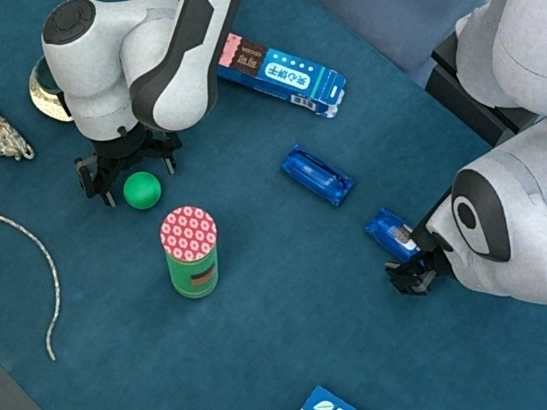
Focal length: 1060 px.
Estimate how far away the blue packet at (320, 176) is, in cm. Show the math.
Physical span ≈ 9.8 cm
Endpoints: (287, 154), (345, 193)
Span in pixels = √((345 - 287)² + (193 - 154)²) = 70 px
Depth = focal length · physical span / span in pixels = 1060 · 9.8 / 70 = 148.4 cm
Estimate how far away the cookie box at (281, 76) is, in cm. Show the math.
Physical span ≈ 6.6 cm
Endpoints: (274, 95), (289, 55)
Span in pixels = √((289 - 274)² + (95 - 55)²) = 43 px
Depth = focal length · physical span / span in pixels = 1060 · 6.6 / 43 = 162.7 cm
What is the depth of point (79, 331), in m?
1.45
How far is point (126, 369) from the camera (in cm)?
143.0
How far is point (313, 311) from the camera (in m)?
1.45
